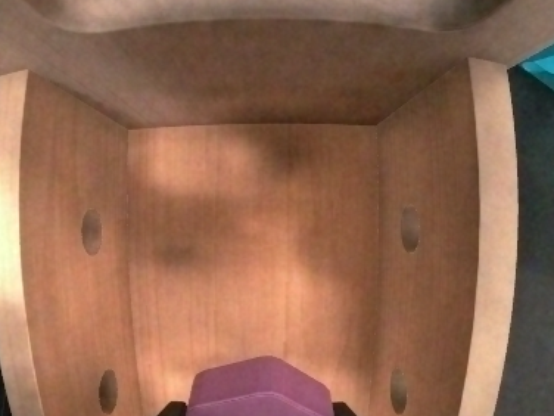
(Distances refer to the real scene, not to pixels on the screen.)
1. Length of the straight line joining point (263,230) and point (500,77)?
92 mm
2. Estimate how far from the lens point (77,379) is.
81 mm
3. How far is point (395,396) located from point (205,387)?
69 mm
